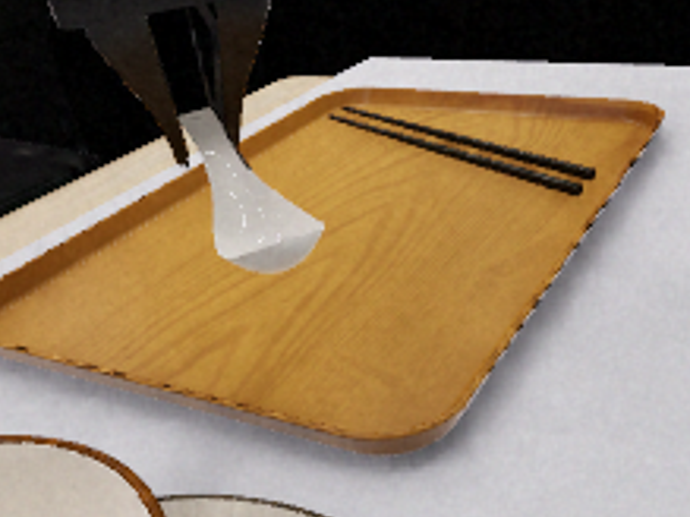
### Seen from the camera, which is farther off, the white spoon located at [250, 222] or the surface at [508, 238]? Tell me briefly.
The surface at [508, 238], I'd say.

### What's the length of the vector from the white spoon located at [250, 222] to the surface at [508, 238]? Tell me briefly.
About 16.4 centimeters apart.

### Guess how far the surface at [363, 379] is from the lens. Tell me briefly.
Looks like 31.0 centimeters.

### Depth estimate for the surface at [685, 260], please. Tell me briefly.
36.4 centimeters or so.

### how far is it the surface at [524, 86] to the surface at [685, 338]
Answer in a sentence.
That's roughly 37.7 centimeters.

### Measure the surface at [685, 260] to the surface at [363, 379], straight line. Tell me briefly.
Close to 17.1 centimeters.

